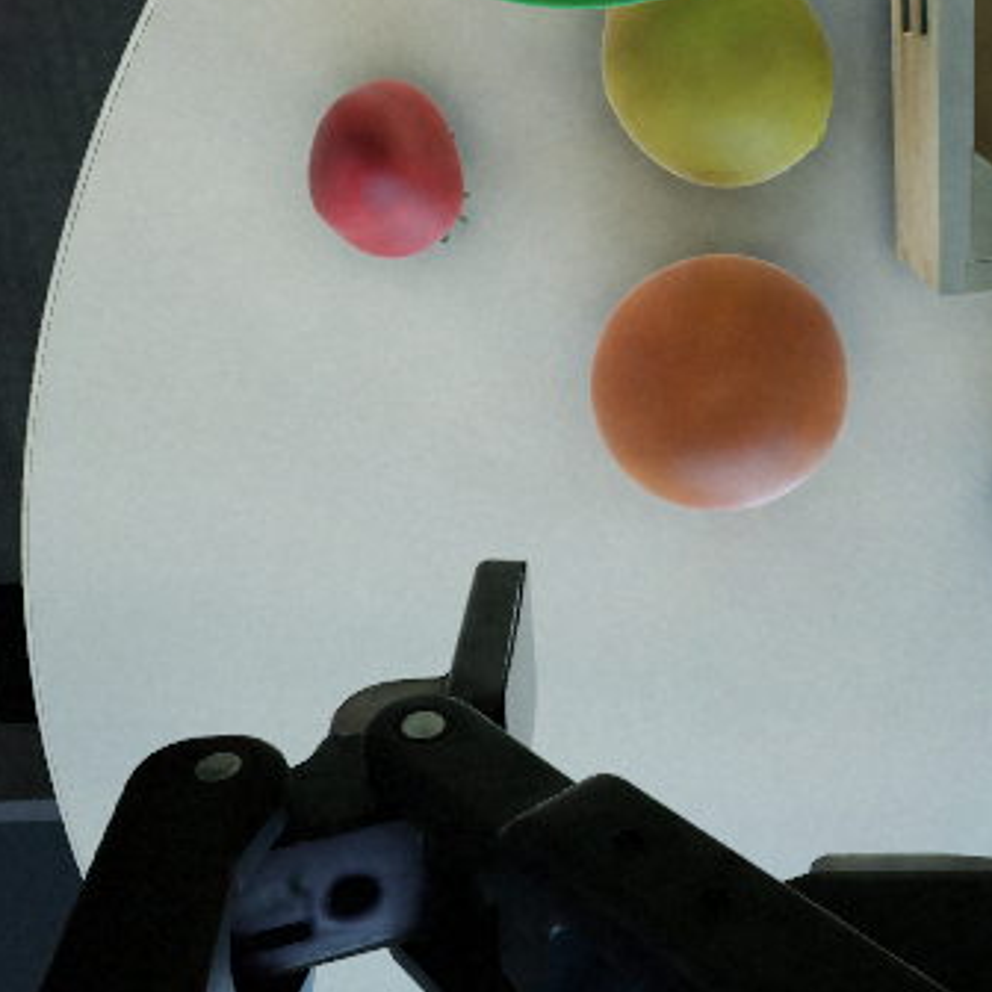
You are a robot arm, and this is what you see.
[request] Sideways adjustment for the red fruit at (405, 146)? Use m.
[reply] Looks like 0.085 m to the left.
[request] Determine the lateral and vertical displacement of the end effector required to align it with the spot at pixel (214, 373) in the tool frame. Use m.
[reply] It's 0.159 m to the left and 0.027 m down in the gripper's frame.
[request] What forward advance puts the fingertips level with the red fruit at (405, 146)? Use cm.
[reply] Estimated 14.9 cm.
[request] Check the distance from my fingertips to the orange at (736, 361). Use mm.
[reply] 130 mm from the fingertips.
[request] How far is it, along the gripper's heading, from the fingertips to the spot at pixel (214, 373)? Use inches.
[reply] The spot at pixel (214, 373) is 7.9 in ahead.
